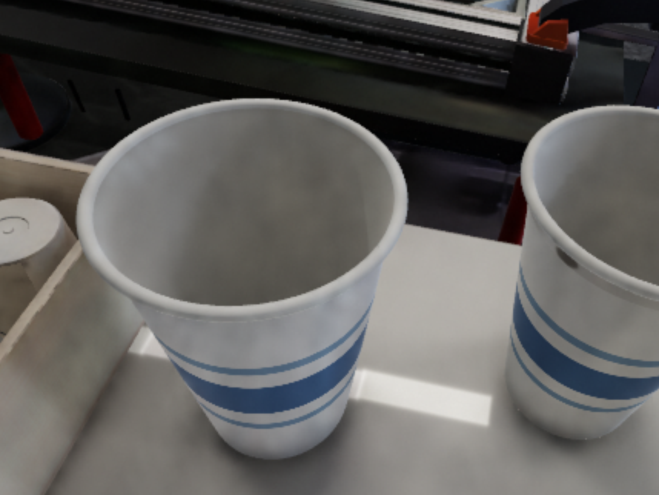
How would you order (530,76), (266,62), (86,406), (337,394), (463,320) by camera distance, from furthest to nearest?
1. (266,62)
2. (530,76)
3. (463,320)
4. (86,406)
5. (337,394)

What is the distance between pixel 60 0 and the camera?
505 mm

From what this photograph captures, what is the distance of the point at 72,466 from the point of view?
0.808 ft

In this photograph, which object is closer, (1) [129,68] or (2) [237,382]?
(2) [237,382]

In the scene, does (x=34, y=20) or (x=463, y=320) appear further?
(x=34, y=20)

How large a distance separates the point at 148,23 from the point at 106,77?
1.62m

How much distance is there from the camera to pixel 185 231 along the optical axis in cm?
22.8

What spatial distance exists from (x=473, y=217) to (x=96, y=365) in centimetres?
139.0

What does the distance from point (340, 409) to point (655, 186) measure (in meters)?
0.15

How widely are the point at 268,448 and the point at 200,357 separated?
0.236ft

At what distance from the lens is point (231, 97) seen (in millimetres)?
442

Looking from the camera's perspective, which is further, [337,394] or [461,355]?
[461,355]

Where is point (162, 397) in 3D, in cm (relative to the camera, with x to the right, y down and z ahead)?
(-6.8, 6.2, 26.5)

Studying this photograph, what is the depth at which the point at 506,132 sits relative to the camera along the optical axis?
393 millimetres

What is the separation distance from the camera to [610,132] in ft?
0.70

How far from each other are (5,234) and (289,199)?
0.11 metres

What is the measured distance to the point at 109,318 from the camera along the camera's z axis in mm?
261

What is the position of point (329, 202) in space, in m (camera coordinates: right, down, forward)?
(0.001, -0.016, 0.227)

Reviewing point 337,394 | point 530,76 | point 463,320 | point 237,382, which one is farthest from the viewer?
point 530,76

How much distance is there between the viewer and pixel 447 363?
27.2 cm

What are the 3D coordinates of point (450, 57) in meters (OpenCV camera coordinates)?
(0.085, -0.132, 0.428)

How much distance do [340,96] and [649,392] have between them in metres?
0.28

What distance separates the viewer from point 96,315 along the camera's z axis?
251 millimetres
